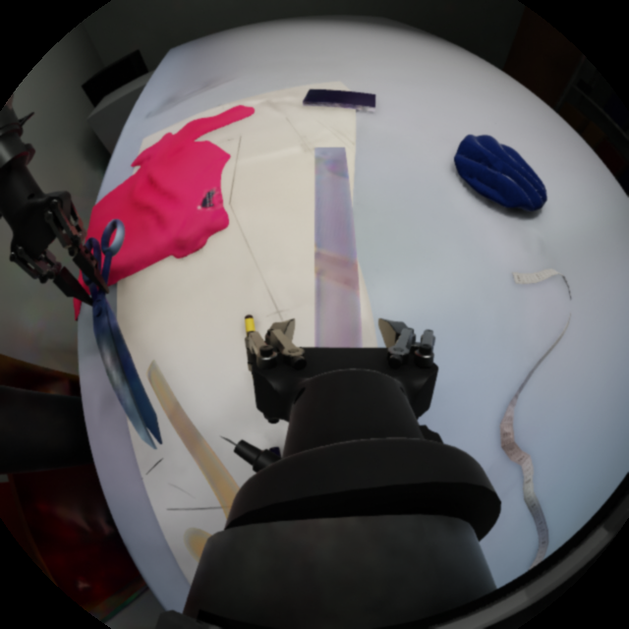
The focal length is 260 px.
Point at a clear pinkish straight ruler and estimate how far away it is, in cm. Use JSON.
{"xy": [330, 200], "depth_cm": 33.8}
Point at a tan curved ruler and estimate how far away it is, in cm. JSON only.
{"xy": [214, 465], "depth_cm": 23.9}
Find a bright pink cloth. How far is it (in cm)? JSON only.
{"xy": [186, 194], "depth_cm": 35.2}
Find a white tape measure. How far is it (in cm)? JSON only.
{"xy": [506, 432], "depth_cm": 22.7}
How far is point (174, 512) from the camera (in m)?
0.219
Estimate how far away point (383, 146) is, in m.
0.381
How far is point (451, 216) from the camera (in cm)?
33.0
